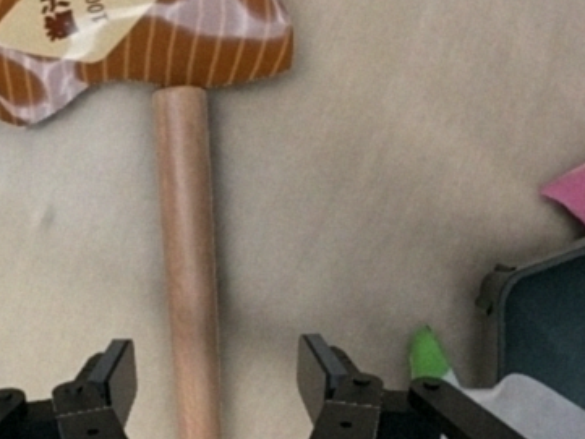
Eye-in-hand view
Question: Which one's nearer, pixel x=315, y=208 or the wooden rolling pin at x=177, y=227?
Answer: The wooden rolling pin at x=177, y=227.

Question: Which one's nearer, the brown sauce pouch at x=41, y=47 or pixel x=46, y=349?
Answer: The brown sauce pouch at x=41, y=47.

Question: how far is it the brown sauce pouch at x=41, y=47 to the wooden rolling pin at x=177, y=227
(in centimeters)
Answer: Roughly 11.5 cm.

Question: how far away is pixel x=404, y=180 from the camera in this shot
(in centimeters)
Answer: I'd say 23.6 cm.

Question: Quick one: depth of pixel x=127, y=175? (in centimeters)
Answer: About 20.5 cm from the camera.

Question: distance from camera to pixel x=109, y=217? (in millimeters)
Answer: About 206 mm.

